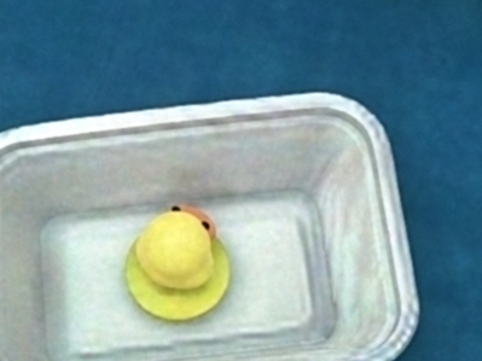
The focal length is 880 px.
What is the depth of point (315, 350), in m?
0.37
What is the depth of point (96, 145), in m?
0.39
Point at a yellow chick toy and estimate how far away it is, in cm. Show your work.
Pixel: (180, 243)
Edge pixels: (171, 287), (179, 205)
Size in the image = √((179 − 171)² + (287 − 205)²) = 82 px
Physical size ≈ 3.7 cm
Distance = focal length × physical size / size in the image = 880 × 3.7 / 82 = 39.7 cm
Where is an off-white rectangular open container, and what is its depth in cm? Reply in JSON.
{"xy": [354, 310], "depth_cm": 39.0}
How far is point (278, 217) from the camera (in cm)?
42.3
